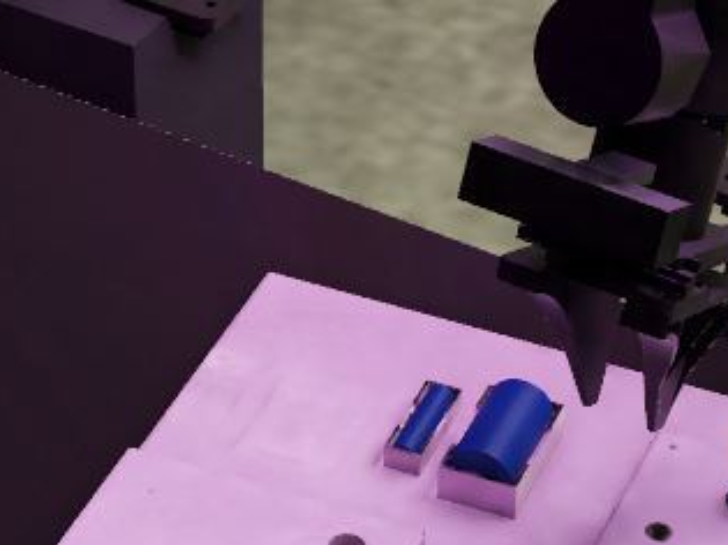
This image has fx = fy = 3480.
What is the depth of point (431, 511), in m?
1.632
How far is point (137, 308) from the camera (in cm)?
174.1
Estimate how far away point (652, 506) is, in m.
1.632
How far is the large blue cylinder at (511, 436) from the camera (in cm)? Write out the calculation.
Physical size ≈ 3.1 cm
Opposite edges: (476, 415), (533, 450)
Size in the image = √((533 − 476)² + (450 − 415)²) = 67 px
Distance = focal length × physical size / size in the image = 3480 × 3.1 / 67 = 161.0 cm
